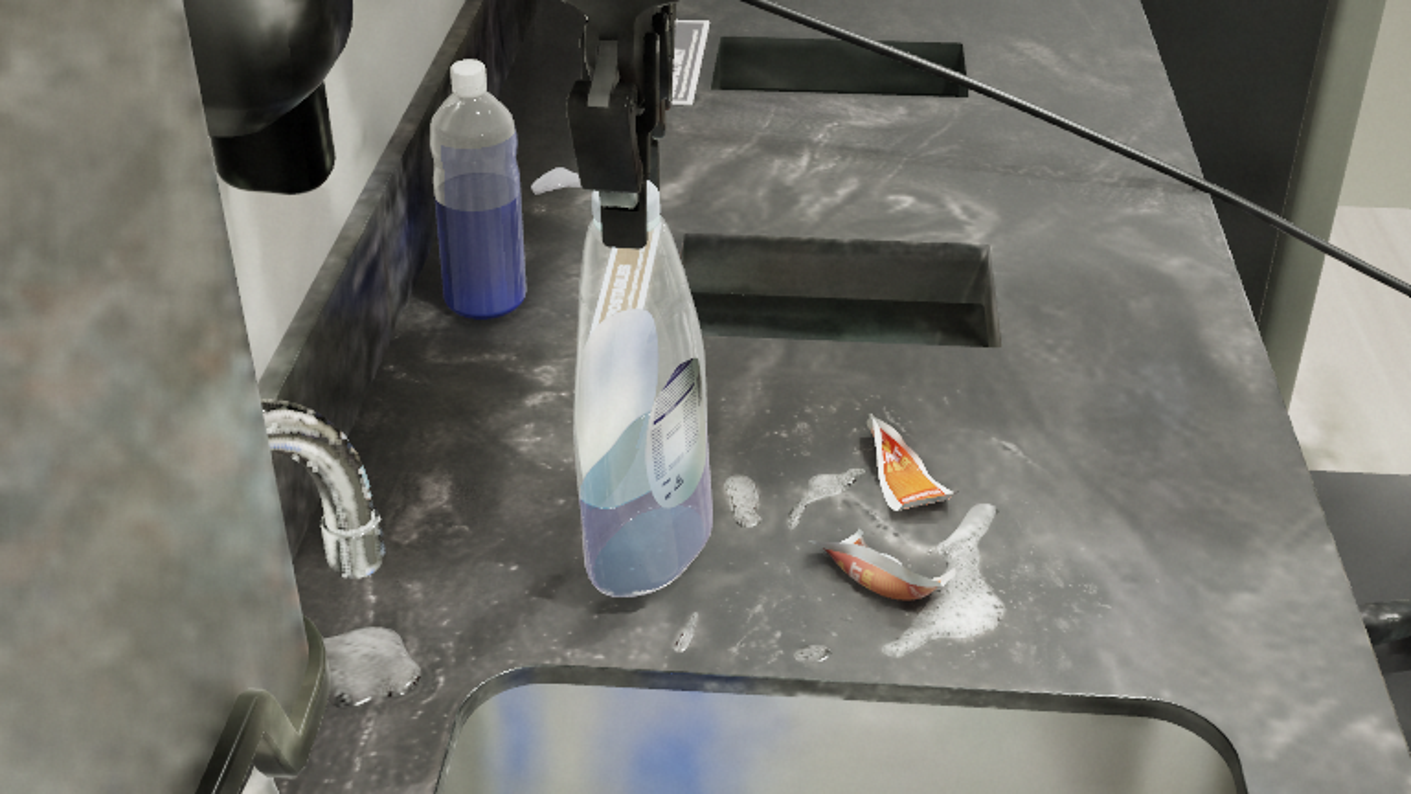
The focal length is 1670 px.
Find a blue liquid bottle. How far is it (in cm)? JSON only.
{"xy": [471, 236], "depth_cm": 113.0}
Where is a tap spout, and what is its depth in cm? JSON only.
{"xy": [322, 449], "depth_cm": 59.9}
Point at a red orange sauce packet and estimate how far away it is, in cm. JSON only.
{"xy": [915, 486], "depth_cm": 100.2}
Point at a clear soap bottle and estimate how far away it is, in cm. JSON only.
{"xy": [627, 500], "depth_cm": 86.8}
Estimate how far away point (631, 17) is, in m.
0.721
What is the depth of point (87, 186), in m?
0.282
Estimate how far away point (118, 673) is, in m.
0.301
